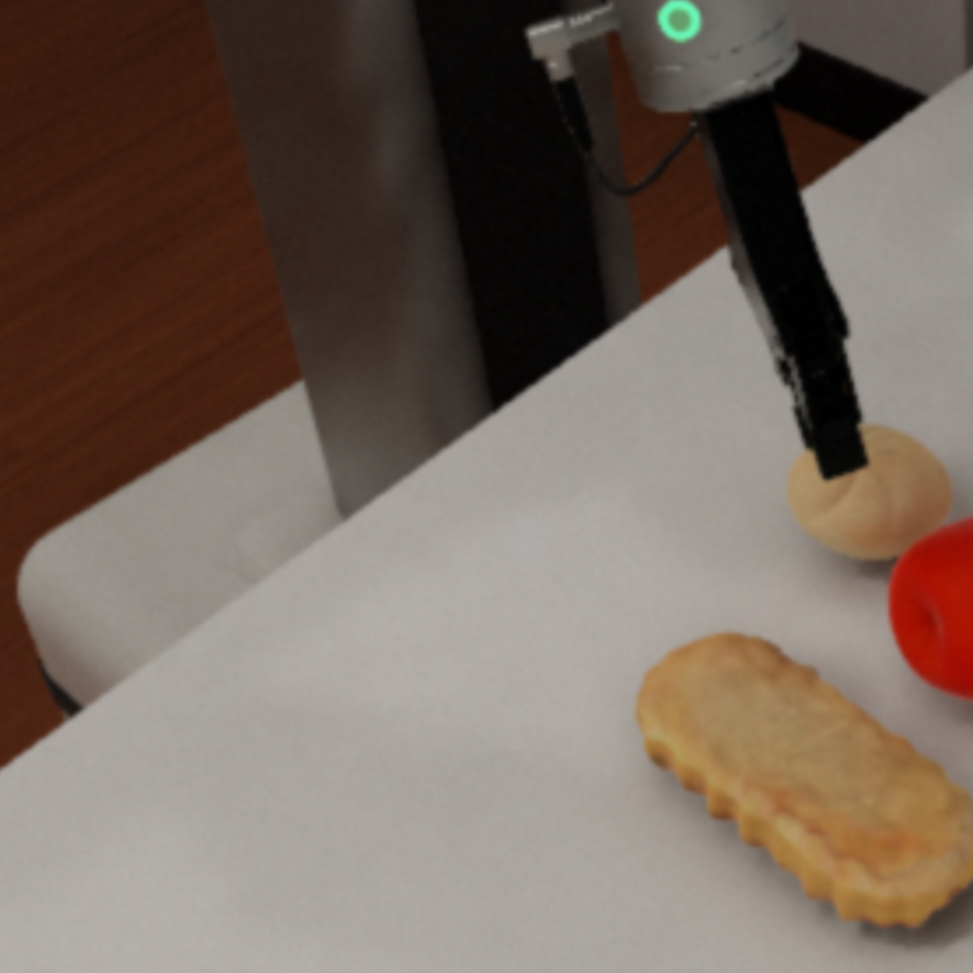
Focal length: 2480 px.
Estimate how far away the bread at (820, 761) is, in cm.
90.7
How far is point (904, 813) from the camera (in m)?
0.862
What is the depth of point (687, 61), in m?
0.806
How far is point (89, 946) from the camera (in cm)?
88.5
